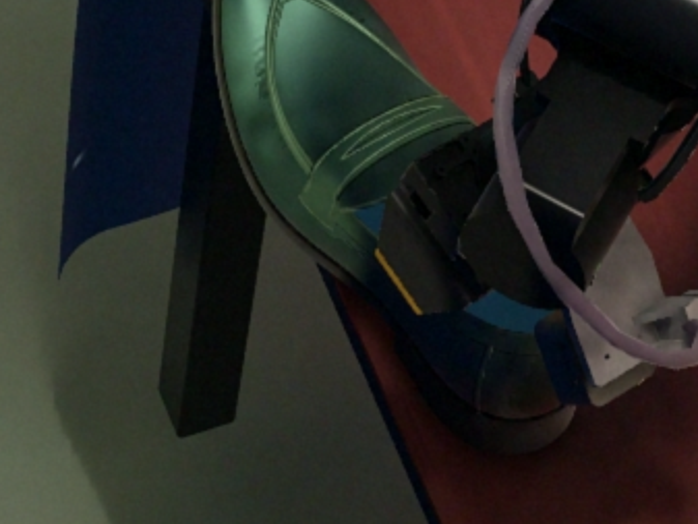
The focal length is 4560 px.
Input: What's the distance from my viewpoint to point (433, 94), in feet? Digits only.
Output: 7.0
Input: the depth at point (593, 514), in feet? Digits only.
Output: 6.9
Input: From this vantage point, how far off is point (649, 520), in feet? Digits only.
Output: 6.9
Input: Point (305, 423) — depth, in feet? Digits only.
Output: 9.7
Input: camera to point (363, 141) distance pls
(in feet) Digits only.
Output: 7.0
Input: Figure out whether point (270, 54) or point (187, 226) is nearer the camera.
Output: point (270, 54)
